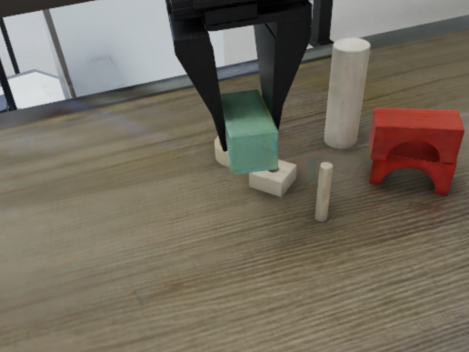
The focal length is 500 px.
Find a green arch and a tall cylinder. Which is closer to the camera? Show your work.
Green arch: at (245, 107), depth ~ 32.8 cm
Tall cylinder: at (354, 65), depth ~ 40.1 cm
Compare the depths: 32.8 < 40.1
Closer to the camera: green arch
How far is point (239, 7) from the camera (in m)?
0.276
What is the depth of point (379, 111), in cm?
38.3
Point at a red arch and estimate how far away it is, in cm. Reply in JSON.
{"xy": [444, 128], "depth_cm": 35.6}
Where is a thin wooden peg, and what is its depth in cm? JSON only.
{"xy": [323, 200], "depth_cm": 36.7}
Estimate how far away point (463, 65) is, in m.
0.555
